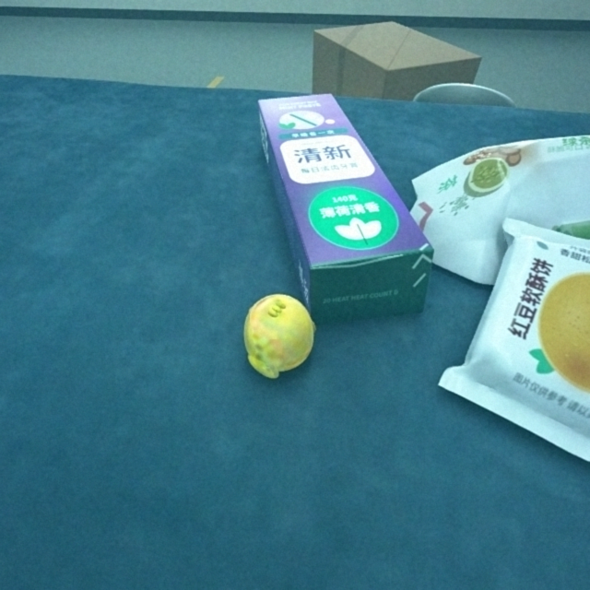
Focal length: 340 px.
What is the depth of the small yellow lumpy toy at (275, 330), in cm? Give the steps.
Physical size ~ 3.1 cm
Edges: (259, 301), (295, 366)
Size in pixels = sqrt((295 - 259)**2 + (366 - 301)**2) = 74 px
Depth = focal length * physical size / size in pixels = 340 * 3.1 / 74 = 14.2 cm
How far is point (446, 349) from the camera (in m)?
0.159
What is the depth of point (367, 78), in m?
1.381
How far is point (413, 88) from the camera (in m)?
1.352
